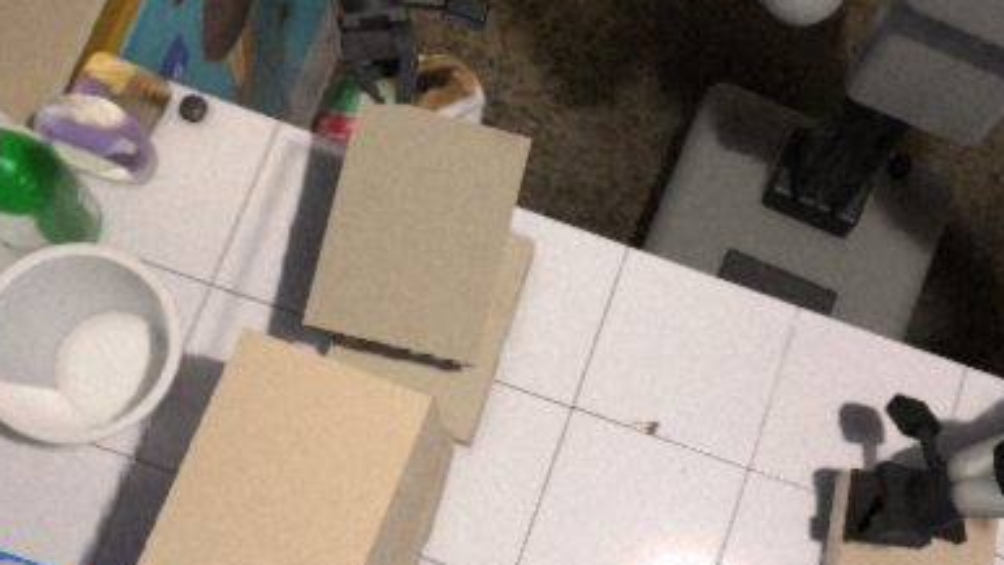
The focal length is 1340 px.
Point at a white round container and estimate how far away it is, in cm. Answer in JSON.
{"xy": [74, 329], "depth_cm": 138.6}
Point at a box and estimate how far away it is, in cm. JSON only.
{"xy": [412, 196], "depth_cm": 124.5}
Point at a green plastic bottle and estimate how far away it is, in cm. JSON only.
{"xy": [32, 220], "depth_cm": 124.1}
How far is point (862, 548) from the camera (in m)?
1.378
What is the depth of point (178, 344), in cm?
126.9
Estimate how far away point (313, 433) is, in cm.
106.3
